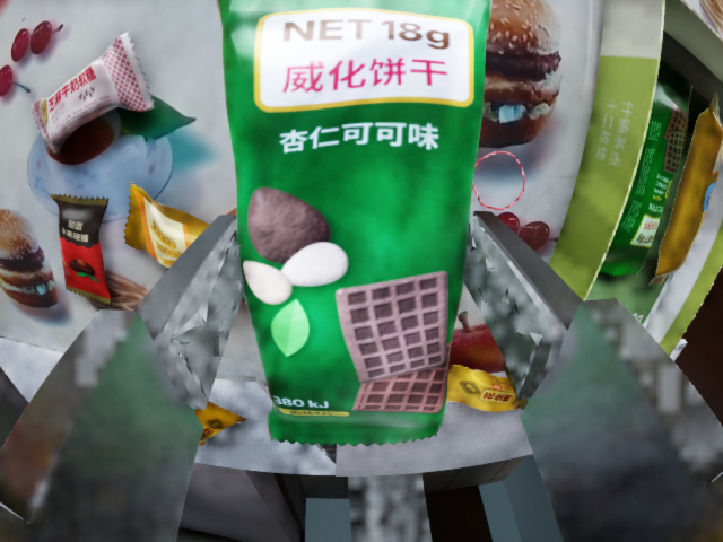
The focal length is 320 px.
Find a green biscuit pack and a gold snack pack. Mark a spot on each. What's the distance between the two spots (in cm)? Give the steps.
Green biscuit pack: pixel (319, 255), depth: about 6.3 cm
Gold snack pack: pixel (672, 259), depth: about 14.4 cm
Difference across the image: about 21.3 cm
Depth difference = 14.4 - 6.3 = 8.1 cm
Total distance = sqrt(difference across the image^2 + depth difference^2) = sqrt(21.3^2 + 8.1^2) = 22.8 cm
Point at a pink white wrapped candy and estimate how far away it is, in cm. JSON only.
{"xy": [62, 111], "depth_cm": 8.9}
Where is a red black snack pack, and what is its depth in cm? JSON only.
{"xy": [80, 271], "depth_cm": 14.1}
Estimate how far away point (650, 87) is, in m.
0.08
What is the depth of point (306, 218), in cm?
6.0
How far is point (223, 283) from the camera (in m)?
0.05
